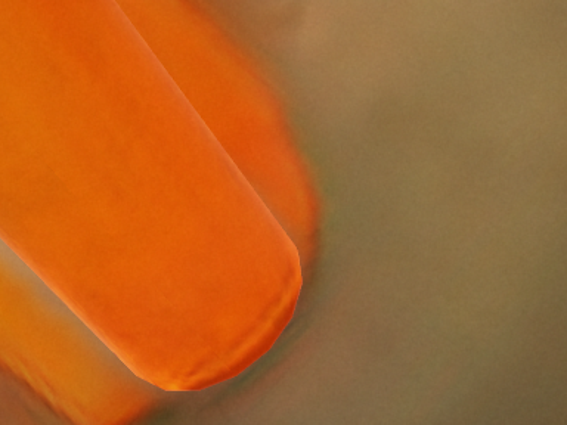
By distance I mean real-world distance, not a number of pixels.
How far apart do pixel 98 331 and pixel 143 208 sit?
4.1 cm

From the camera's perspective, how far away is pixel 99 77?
239 mm

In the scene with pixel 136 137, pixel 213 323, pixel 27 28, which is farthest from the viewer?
pixel 213 323

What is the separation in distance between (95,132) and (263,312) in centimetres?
6.3

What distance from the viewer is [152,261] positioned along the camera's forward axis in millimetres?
262

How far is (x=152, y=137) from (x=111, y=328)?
4.7 cm

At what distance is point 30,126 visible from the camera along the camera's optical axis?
234 mm

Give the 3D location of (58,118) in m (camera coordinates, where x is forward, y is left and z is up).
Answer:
(0.235, 0.039, 0.016)

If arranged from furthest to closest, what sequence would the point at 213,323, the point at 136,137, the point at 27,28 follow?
the point at 213,323
the point at 136,137
the point at 27,28

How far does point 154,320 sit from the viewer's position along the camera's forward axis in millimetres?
272

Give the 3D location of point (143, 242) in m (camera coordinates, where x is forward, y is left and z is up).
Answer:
(0.258, 0.027, -0.006)

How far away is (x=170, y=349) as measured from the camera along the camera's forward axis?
279mm

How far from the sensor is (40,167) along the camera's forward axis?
24.0 cm

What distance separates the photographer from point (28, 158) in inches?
9.36

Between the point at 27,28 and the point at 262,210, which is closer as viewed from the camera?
the point at 27,28

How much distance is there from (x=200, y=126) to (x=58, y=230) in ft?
0.121

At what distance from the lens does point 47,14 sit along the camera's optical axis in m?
0.228

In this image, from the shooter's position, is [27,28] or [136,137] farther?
[136,137]

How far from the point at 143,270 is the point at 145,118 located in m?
0.031

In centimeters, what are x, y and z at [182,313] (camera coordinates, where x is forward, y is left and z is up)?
(27.2, 2.0, -2.0)

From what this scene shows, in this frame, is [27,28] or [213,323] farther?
[213,323]

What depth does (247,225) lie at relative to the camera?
0.910ft
